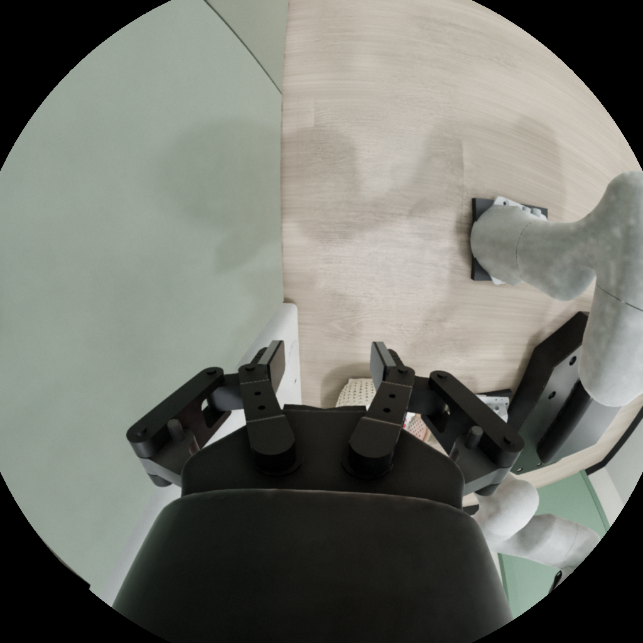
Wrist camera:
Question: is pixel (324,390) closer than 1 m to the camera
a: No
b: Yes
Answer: b

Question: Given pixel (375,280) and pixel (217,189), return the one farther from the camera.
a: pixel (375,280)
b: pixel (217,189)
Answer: a

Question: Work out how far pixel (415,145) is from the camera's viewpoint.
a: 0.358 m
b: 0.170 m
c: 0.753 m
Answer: a

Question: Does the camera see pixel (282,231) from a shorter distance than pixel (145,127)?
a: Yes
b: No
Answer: b

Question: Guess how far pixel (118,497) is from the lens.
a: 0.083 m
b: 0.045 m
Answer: a

